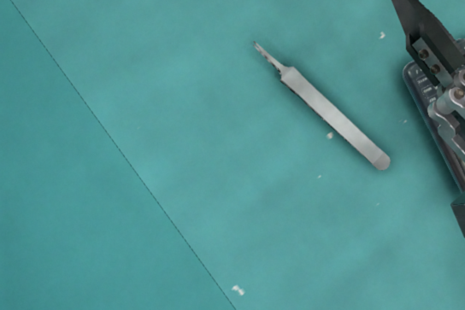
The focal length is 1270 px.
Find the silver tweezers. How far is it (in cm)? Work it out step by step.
Pixel: (319, 107)
Edge pixels: (257, 46), (386, 168)
Size in pixels = sqrt((386 - 257)^2 + (168 - 46)^2) = 178 px
Real size ≈ 12.7 cm
Distance from the camera = focal length * real size / size in pixels = 1270 * 12.7 / 178 = 90.6 cm
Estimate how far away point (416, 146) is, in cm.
91.2
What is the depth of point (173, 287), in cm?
91.0
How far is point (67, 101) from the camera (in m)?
0.925
